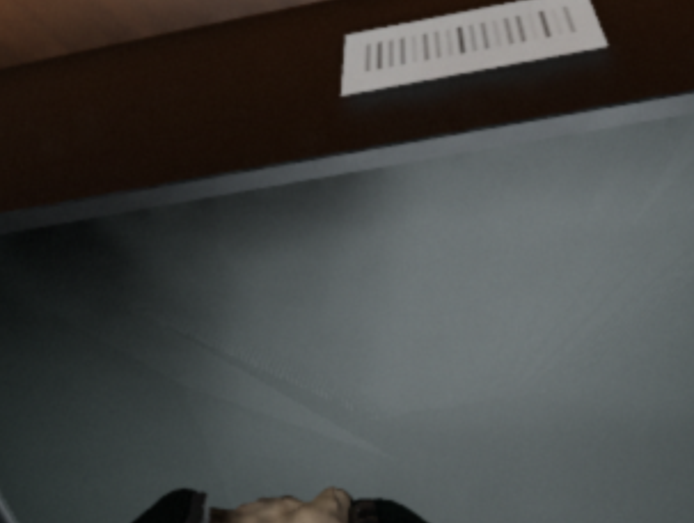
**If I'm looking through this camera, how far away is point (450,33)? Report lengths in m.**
0.13 meters

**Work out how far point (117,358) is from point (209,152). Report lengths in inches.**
3 inches

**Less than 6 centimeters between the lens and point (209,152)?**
no

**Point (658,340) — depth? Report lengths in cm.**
18 centimeters

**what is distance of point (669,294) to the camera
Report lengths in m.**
0.18 meters

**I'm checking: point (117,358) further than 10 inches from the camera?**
no

